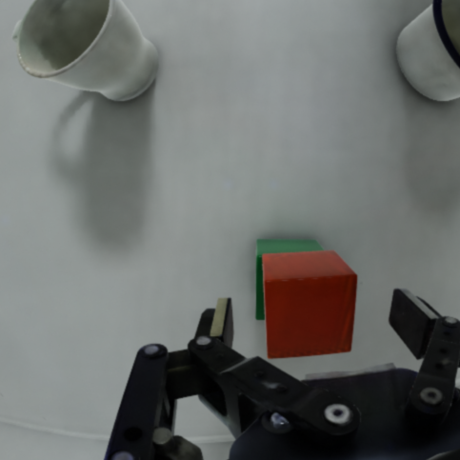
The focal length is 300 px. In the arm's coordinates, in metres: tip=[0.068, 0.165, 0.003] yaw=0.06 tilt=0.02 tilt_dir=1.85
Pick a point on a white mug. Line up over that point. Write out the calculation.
White mug: at (85, 40)
Going straight down, the gripper lands at: (300, 274)
Offset right in the picture ≈ -0.159 m
Offset up in the picture ≈ 0.184 m
Picture right, in the arm's axes = (cos(yaw), sin(yaw)) = (cos(0.06), sin(0.06)) = (0.998, 0.060)
Picture up, in the arm's axes = (-sin(yaw), cos(yaw)) = (-0.060, 0.998)
Move = offset right × picture right + offset up × picture up = -0.159 × (0.998, 0.060) + 0.184 × (-0.060, 0.998) = (-0.170, 0.174) m
Target = tip + move = (0.068, 0.165) + (-0.170, 0.174) = (-0.102, 0.339) m
Length of the move = √((-0.170)² + 0.174²) = 0.243 m
Already lined up (within 0.02 m)? 0.243 ≥ 0.02, so no
